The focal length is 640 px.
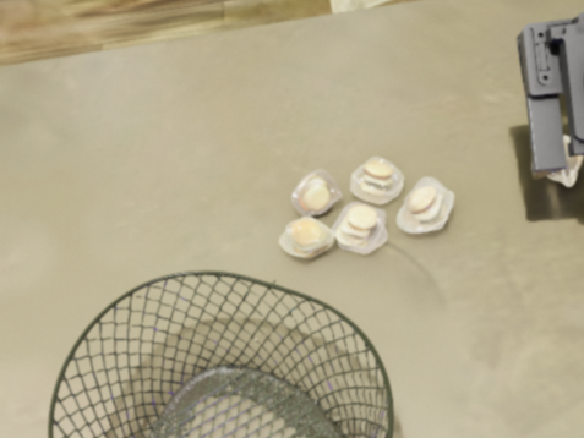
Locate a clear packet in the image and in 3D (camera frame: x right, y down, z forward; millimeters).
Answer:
(431, 195), at (110, -19, 523)

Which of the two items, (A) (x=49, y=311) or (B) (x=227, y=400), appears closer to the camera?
(B) (x=227, y=400)

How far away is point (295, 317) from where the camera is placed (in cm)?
50.8

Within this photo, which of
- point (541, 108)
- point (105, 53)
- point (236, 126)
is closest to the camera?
point (541, 108)

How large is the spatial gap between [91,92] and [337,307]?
390 millimetres

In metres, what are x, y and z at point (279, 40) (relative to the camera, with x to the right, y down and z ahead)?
(-0.015, -0.201, 0.725)

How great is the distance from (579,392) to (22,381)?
0.410 meters

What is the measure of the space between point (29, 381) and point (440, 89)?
46.5 centimetres

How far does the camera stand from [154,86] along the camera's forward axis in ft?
2.296

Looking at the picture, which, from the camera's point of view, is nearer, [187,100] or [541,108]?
[541,108]

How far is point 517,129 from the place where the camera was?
1.993 ft

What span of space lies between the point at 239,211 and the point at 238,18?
187.2 cm

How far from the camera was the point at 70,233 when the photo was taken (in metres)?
0.582

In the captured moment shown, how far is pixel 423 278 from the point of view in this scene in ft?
1.706

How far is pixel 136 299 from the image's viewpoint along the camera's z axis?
531 millimetres

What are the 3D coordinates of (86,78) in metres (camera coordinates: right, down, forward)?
(-0.238, -0.163, 0.721)

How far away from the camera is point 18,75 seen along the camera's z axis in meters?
0.740

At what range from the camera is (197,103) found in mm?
675
